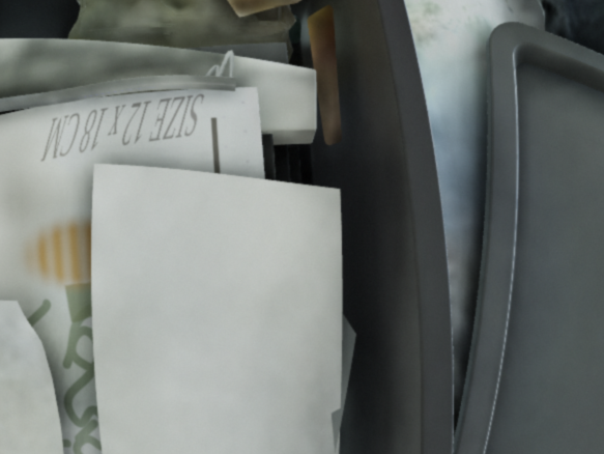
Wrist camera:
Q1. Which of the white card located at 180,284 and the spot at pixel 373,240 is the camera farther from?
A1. the spot at pixel 373,240

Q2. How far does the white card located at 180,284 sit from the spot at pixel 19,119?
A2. 9 cm

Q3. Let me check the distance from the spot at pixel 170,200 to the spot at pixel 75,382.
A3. 7 cm

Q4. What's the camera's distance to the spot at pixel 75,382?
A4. 14 cm

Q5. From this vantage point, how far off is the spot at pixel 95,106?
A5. 15 cm

